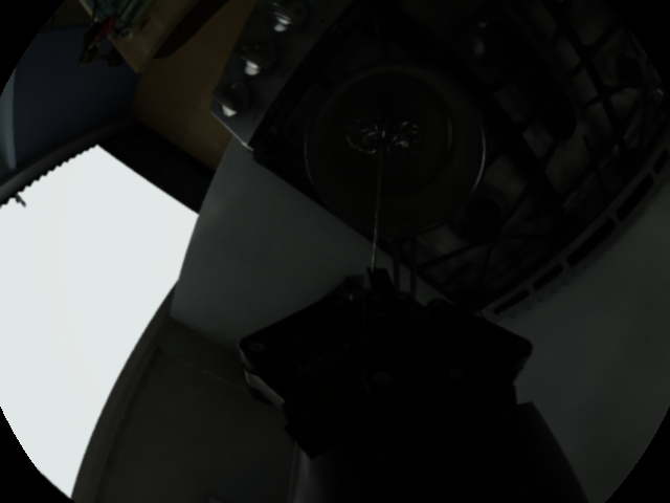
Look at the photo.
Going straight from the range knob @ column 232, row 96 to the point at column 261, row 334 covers 324 mm.
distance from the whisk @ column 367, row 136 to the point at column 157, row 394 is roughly 841 mm
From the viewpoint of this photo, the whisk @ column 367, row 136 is 147 mm away.
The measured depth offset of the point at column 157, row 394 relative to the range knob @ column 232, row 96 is 265 mm.
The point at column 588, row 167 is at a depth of 251 mm.
